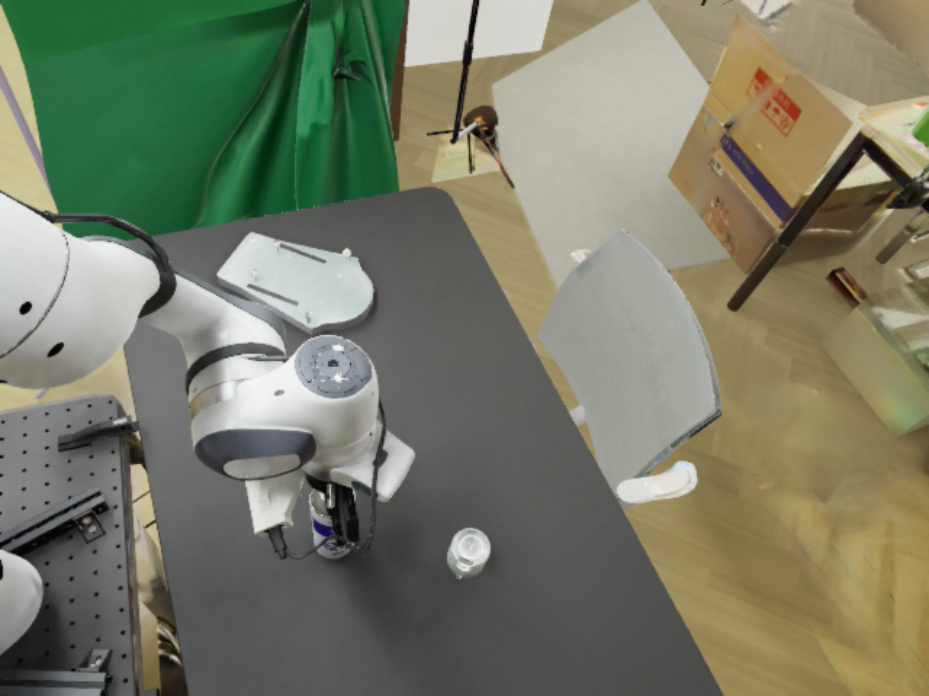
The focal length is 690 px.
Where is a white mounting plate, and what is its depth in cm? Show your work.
Position in the image: (341, 296)
Endpoints: (241, 243), (367, 313)
Apparent size = √((367 − 241)² + (313 − 243)²) = 144 px
Actual size ≈ 28.2 cm
Distance = focal length × actual size ÷ apparent size = 690 × 28.2 ÷ 144 = 135.1 cm
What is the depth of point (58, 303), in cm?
43.7
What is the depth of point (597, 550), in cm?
108.9
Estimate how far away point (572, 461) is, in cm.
117.1
